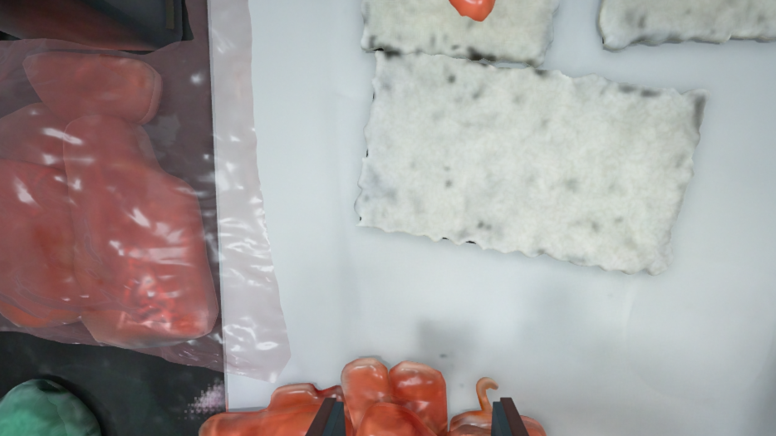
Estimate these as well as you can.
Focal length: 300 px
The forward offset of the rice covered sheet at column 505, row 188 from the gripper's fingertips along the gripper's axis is 8 cm.
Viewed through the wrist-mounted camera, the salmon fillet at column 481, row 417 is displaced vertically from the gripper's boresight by 6 cm down.
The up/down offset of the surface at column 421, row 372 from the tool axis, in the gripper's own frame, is 3 cm down.
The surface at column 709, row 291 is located 20 cm from the end effector's fingertips.
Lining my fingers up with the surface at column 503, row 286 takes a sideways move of 5 cm right.
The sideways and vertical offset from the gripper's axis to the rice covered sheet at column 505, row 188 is 5 cm right and 8 cm up.
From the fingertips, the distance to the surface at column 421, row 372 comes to 8 cm.
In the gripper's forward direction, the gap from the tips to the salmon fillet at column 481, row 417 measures 6 cm.
